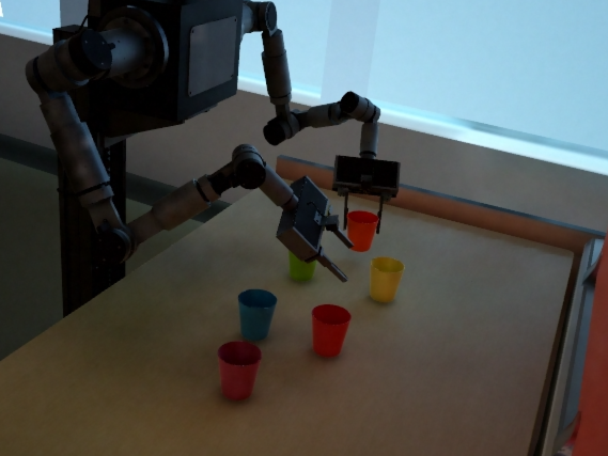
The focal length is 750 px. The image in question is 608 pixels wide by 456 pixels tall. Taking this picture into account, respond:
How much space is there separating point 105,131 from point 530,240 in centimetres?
116.7

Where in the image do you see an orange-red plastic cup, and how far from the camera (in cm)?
(358,229), 178.2 cm

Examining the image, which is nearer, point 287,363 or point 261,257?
point 287,363

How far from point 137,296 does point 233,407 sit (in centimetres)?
41.4

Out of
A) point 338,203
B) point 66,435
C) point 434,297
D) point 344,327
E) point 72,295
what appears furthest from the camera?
point 338,203

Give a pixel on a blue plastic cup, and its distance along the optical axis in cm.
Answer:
(263, 300), 149.7 cm

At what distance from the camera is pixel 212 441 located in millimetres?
1194

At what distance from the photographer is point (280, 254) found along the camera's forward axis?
6.007 feet

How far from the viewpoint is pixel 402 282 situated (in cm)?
176.5

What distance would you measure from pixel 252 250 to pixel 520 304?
0.645m

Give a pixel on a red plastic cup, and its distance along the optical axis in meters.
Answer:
(332, 330), 1.406 meters

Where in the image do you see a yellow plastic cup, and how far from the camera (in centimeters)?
[389,272], 162.1 centimeters

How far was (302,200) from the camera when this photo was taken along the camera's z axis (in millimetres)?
1459

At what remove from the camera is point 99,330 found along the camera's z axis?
144.7 cm

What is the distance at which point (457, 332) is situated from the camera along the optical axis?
62.36 inches

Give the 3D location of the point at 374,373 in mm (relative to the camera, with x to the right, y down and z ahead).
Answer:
(133, 275, 1416)

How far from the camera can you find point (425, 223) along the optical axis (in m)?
2.104

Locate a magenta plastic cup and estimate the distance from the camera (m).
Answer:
(244, 359), 1.325 m

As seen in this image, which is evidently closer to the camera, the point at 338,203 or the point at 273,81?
the point at 273,81

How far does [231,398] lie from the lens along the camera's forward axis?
129.0 centimetres

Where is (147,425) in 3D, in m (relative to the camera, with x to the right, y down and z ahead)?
(-0.254, 0.322, 1.212)

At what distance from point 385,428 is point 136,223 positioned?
0.578 metres
